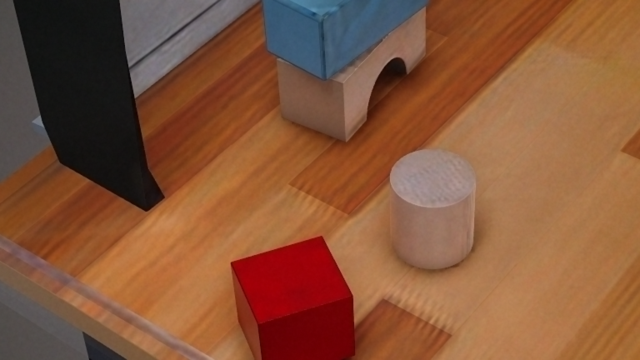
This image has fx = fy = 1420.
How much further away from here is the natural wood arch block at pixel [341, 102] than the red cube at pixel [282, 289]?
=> 7.8 centimeters.
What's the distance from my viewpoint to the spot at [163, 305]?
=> 47.8 centimeters.
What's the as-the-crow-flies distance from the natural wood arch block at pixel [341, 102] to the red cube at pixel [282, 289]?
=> 10.2 centimeters.
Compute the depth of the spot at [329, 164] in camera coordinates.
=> 52.5 centimeters.
